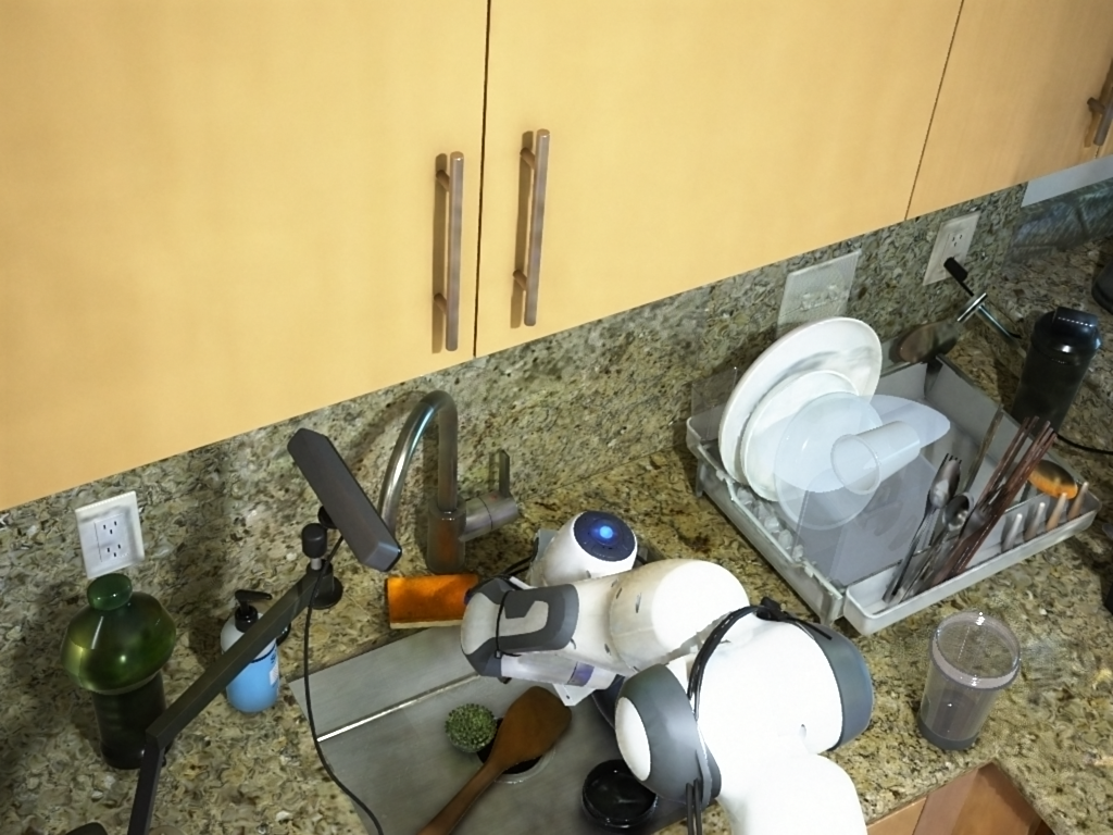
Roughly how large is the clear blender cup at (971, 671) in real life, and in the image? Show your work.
Actual span ≈ 17.3 cm
Edge pixels: (958, 749), (981, 612)
Span in the image = sqrt((981 - 958)^2 + (749 - 612)^2) = 139 px
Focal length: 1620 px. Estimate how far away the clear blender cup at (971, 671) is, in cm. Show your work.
Depth = focal length * actual span / span in the image = 1620 * 17.3 / 139 = 201.6 cm
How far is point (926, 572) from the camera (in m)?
2.06
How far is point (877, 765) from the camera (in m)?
1.92
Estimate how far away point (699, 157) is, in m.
1.50
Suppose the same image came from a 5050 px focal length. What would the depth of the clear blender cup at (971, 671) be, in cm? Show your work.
Depth = focal length * actual span / span in the image = 5050 * 17.3 / 139 = 628.5 cm
